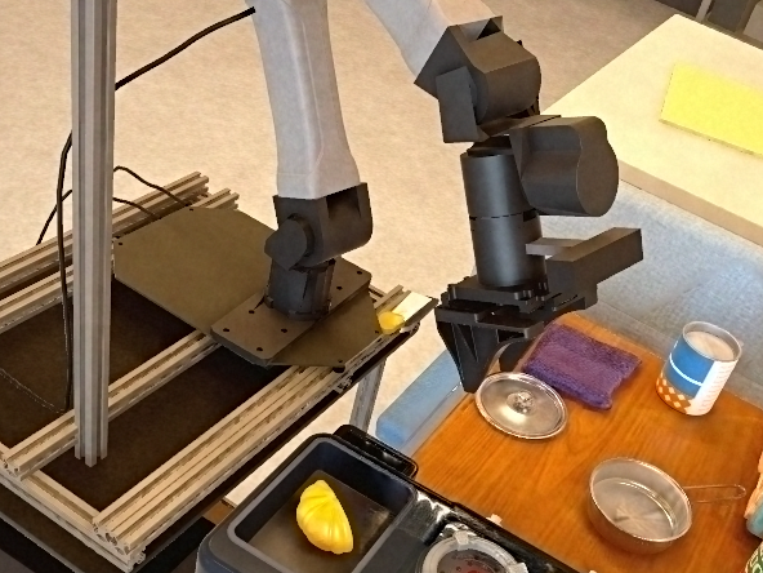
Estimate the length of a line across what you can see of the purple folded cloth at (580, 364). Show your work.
True span: about 10.1 cm
Endpoints: (538, 343), (621, 384)
Span in pixels = sqrt((621 - 538)^2 + (384 - 343)^2) = 93 px
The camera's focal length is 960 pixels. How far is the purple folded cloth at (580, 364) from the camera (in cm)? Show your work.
Depth = focal length * true span / span in pixels = 960 * 10.1 / 93 = 104.3 cm
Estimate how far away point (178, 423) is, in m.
0.91
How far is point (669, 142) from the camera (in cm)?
148.8
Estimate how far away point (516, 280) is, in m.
0.76
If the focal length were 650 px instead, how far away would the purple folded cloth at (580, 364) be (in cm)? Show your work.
Depth = focal length * true span / span in pixels = 650 * 10.1 / 93 = 70.6 cm
